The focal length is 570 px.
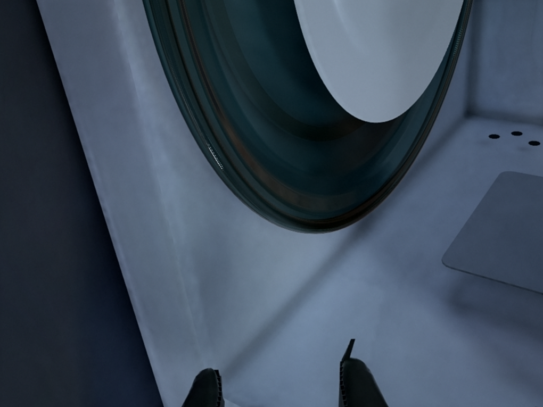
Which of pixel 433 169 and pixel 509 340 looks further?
pixel 433 169

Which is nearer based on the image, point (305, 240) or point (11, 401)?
point (11, 401)

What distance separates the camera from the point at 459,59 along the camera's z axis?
33.7 centimetres

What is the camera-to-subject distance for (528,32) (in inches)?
13.14

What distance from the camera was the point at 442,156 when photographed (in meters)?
0.328

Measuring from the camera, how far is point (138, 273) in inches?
7.40

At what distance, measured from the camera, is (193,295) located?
0.180 metres

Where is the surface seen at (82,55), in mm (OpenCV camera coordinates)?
(-49, -38, 148)

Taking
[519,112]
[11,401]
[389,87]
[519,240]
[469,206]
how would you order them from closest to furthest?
[11,401] < [389,87] < [519,240] < [469,206] < [519,112]

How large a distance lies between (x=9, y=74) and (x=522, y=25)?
0.934ft

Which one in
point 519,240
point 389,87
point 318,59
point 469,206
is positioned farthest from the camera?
point 469,206

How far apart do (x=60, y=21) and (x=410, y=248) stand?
174mm

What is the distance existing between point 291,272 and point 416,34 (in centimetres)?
11.2

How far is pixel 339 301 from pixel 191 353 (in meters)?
0.068

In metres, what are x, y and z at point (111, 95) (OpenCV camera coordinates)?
(-0.042, -0.028, 0.149)

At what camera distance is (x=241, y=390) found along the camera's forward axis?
0.199 meters

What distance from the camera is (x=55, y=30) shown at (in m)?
0.150

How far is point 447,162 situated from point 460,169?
0.037 feet

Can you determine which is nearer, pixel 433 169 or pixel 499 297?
pixel 499 297

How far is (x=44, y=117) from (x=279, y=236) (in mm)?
92

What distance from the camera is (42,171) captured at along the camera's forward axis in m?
0.187

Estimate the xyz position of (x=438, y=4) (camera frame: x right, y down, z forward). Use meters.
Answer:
(0.072, -0.086, 0.247)

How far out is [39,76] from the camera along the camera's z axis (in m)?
0.179
